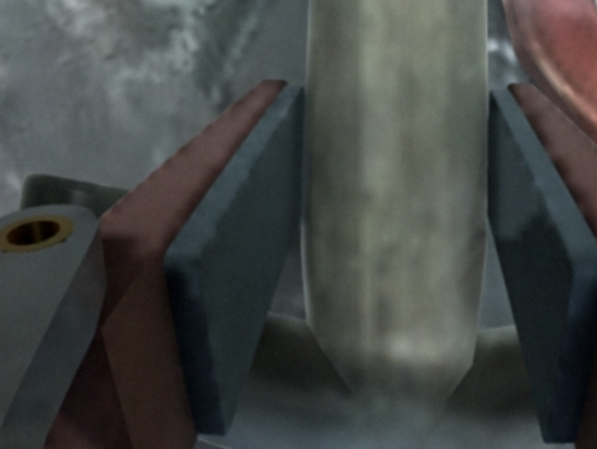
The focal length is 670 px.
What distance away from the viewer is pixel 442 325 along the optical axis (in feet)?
0.304

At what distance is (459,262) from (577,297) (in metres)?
0.044

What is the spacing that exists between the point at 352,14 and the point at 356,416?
5.8cm

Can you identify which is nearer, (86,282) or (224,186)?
(86,282)

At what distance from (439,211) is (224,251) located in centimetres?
4.1

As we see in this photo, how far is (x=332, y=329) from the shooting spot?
0.317ft

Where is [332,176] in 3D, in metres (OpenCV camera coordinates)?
(0.005, -0.007, 0.096)

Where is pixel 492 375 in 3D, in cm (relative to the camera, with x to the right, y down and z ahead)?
(2.9, 2.3, 9.7)

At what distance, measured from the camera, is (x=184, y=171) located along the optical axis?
0.226ft

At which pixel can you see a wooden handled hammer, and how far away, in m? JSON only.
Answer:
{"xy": [399, 198], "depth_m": 0.091}

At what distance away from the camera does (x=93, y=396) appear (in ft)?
0.144

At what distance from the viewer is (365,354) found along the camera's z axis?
9.3cm

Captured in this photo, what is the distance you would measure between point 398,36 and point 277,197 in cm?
2.9

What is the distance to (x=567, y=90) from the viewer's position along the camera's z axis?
0.159 meters

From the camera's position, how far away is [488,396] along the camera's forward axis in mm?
94

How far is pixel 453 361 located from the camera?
0.310 feet
